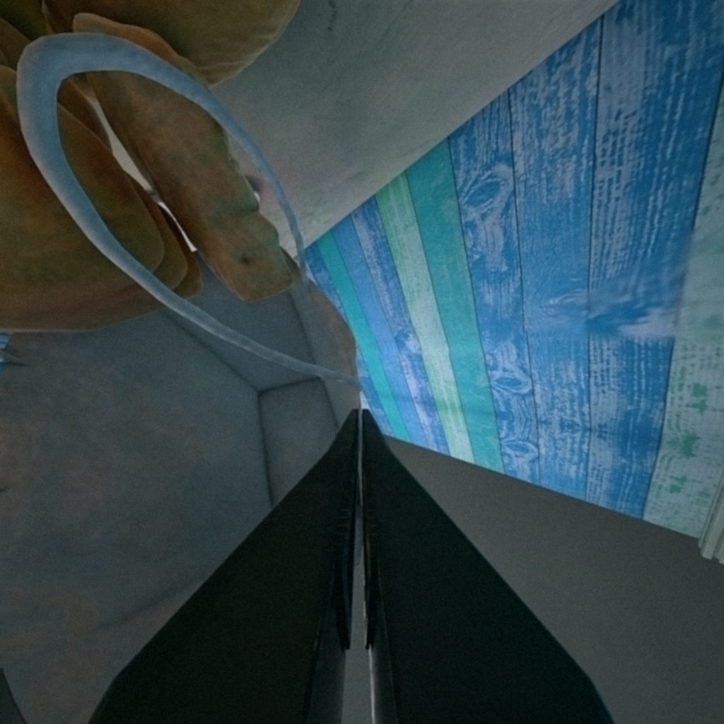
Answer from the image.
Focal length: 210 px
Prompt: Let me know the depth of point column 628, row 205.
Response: 12.1 in.

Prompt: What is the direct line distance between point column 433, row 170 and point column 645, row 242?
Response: 14.6 in.

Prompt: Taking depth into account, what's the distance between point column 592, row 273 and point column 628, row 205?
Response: 3.8 in.

